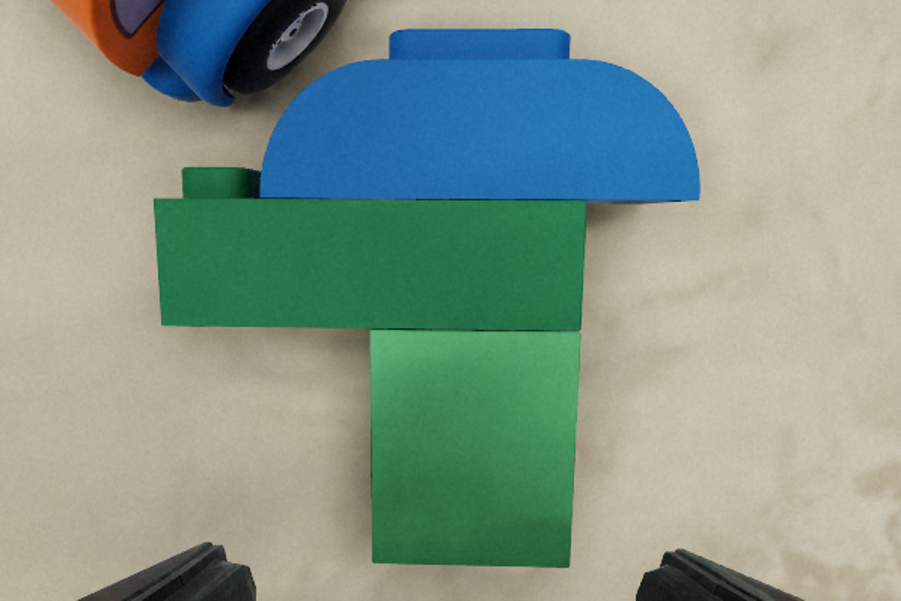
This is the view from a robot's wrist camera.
the spot at [226, 157] left or right of hand	left
the spot at [164, 24] offset from the jaw tips along pointing direction (cm)	5.1
range to the spot at [805, 246] from gripper tips (cm)	9.1
the spot at [226, 157] z distance from camera (cm)	13.6
lateral move to align with the spot at [164, 24] (cm)	left: 4.1
